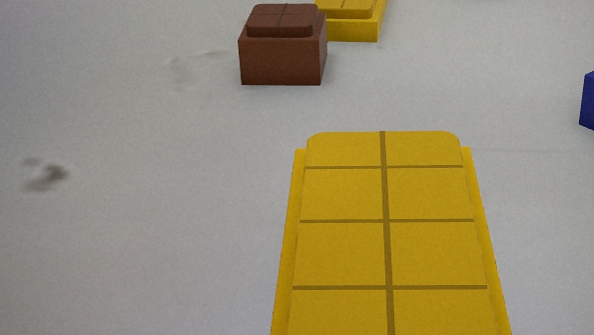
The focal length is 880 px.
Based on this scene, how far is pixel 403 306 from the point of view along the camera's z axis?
11.2 cm

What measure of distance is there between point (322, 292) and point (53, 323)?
13.1 cm

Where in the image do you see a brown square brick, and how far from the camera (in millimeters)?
(276, 34), 340 millimeters

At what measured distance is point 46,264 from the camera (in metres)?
0.249

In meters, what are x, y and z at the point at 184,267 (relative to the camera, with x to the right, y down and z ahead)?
(-0.031, 0.028, 0.245)

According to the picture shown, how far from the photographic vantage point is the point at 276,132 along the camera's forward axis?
0.313m

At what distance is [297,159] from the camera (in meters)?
0.157

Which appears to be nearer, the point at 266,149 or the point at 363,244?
the point at 363,244

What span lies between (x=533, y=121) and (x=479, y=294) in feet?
0.686

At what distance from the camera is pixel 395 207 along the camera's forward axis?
5.23 inches

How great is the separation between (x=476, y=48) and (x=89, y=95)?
0.162 metres

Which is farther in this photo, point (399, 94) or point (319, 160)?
point (399, 94)

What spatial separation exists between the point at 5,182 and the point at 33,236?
0.037 meters

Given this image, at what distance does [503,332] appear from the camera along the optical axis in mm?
114

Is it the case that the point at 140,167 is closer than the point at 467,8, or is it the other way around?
the point at 140,167

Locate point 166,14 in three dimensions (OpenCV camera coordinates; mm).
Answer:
(-63, -74, 427)

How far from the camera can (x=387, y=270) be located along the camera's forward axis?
0.119m

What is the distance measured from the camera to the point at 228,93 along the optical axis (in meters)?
0.344
